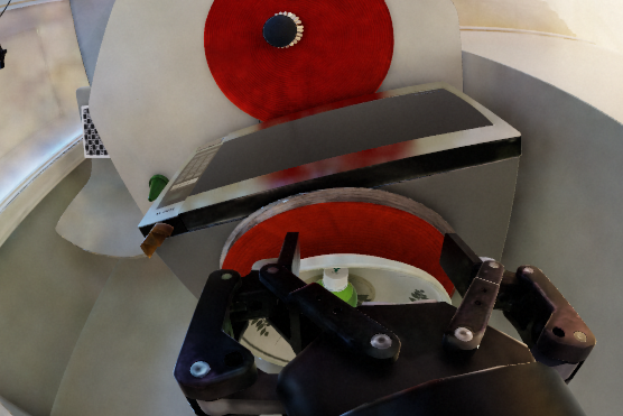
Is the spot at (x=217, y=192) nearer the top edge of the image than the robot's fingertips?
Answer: Yep.
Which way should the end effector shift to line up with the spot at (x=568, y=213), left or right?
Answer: Easy: right.
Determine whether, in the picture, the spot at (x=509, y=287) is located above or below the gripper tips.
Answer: In the picture, the spot at (x=509, y=287) is below the gripper tips.
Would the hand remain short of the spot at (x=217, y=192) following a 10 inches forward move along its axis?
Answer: Nope
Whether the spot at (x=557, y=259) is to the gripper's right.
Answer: Yep
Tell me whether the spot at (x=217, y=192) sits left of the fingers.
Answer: Yep
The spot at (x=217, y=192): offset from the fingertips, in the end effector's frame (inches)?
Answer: You'd move 6.7 inches left, 1.0 inches down and 7.5 inches forward.
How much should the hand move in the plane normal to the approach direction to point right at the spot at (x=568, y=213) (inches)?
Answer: In the gripper's own frame, pointing the fingers straight at the spot at (x=568, y=213) calls for a shift of 11.4 inches right and 0.8 inches down.
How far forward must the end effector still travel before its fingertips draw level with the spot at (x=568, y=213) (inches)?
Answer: I'd say 3.9 inches.
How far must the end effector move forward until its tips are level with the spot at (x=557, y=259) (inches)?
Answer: I'd say 4.1 inches.
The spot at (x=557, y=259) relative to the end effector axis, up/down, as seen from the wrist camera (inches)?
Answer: Looks like 3.7 inches down.
